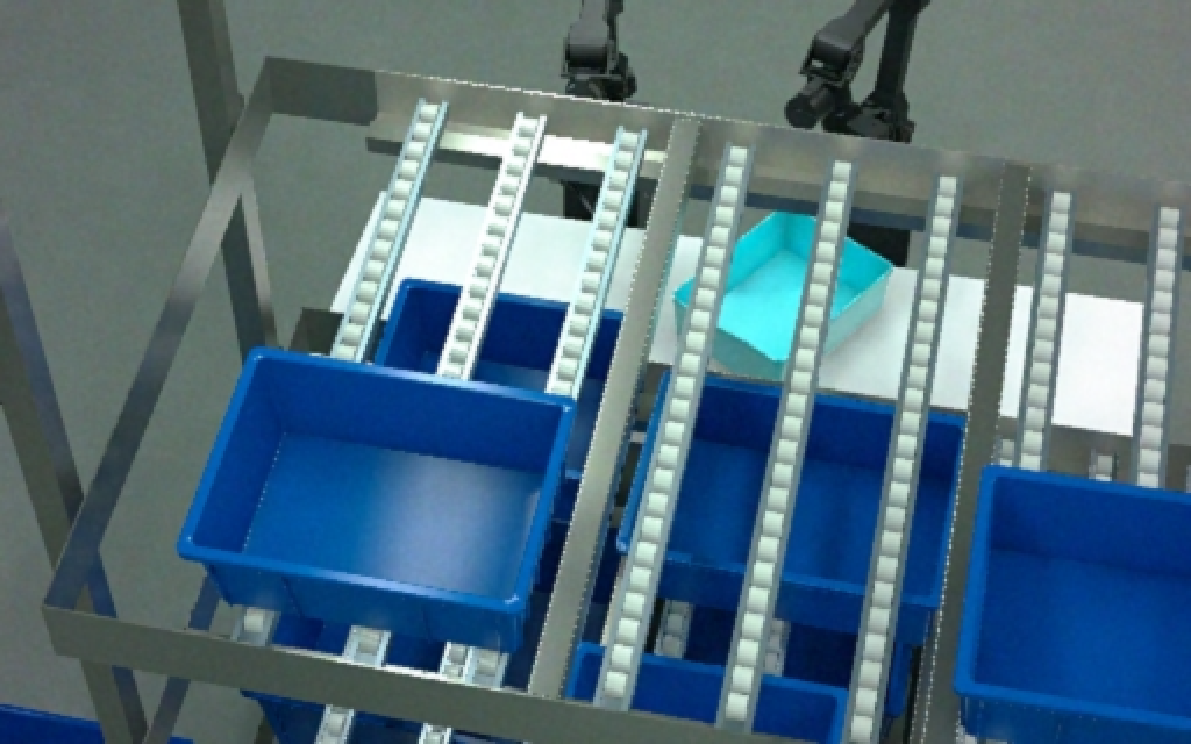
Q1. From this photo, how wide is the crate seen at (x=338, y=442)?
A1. About 0.41 meters

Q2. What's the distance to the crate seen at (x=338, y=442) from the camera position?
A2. About 2.60 meters

